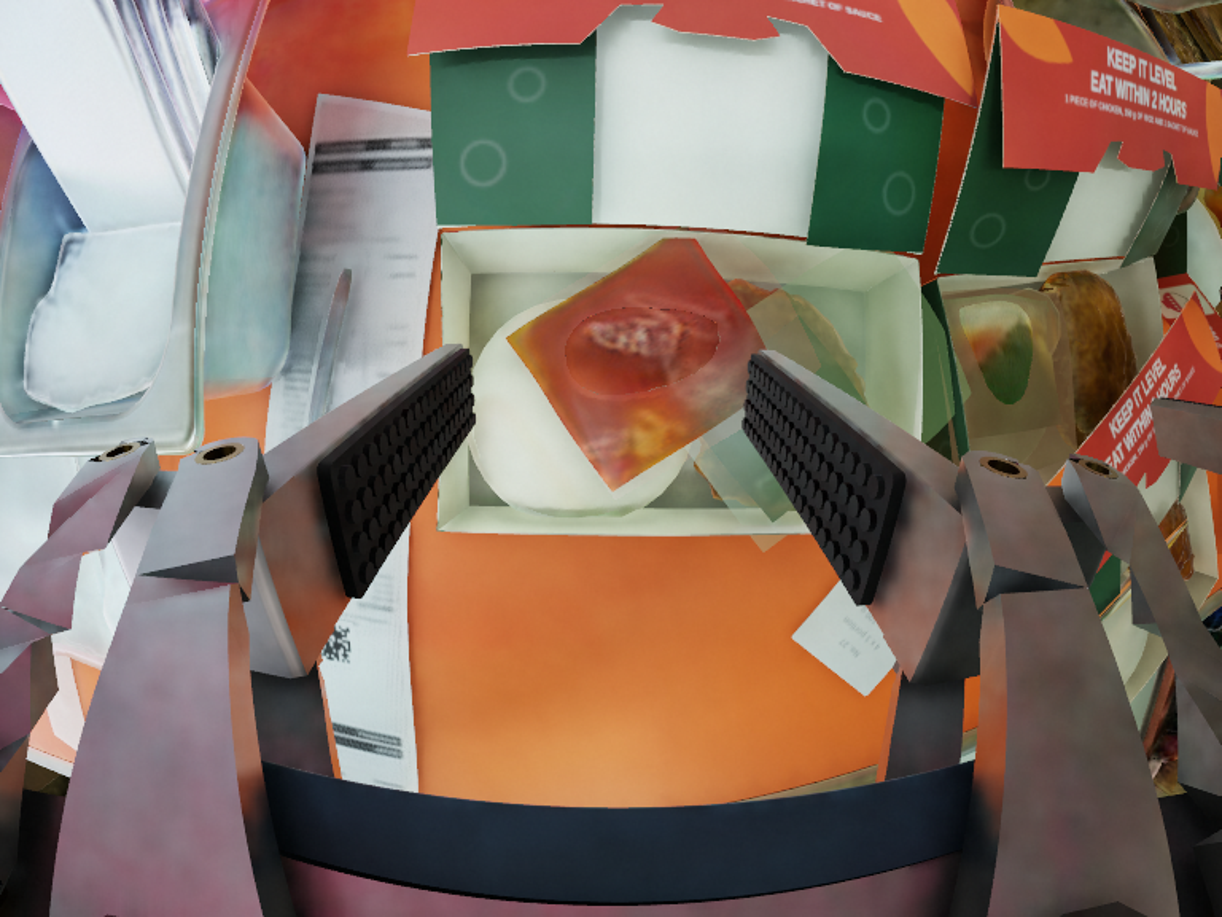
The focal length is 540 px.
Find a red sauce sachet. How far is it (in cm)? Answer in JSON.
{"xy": [664, 395], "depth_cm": 18.0}
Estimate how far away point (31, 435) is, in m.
0.125
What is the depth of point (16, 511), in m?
0.157
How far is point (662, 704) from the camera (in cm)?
24.1
